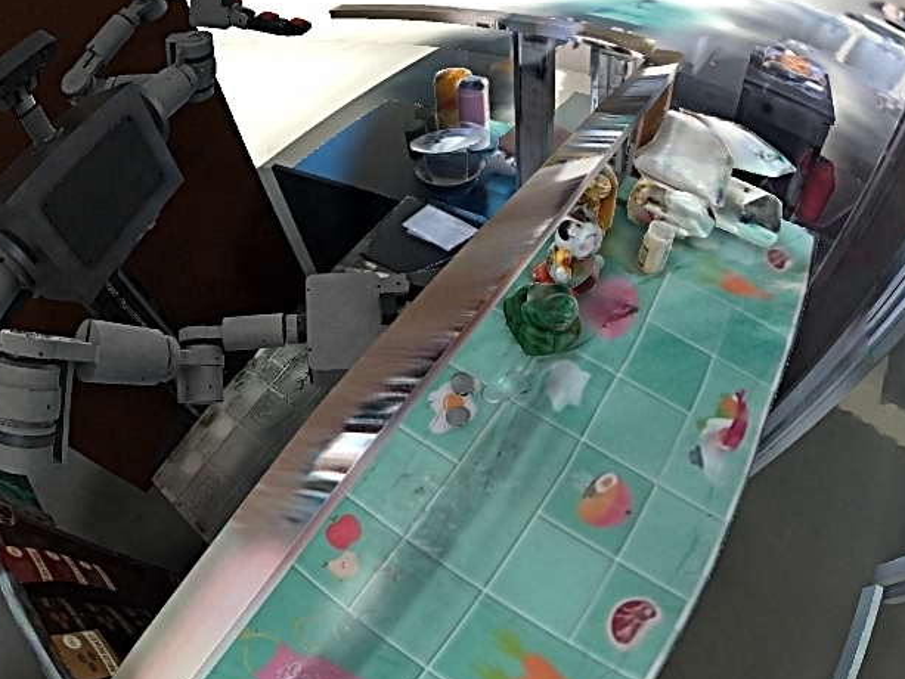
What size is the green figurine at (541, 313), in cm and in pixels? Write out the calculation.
Actual span ≈ 8.8 cm
Edge pixels: (534, 283), (551, 354)
Span in pixels = √((551 - 534)² + (354 - 283)²) = 73 px
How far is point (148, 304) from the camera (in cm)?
104.8
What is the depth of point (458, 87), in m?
1.337
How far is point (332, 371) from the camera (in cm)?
61.1
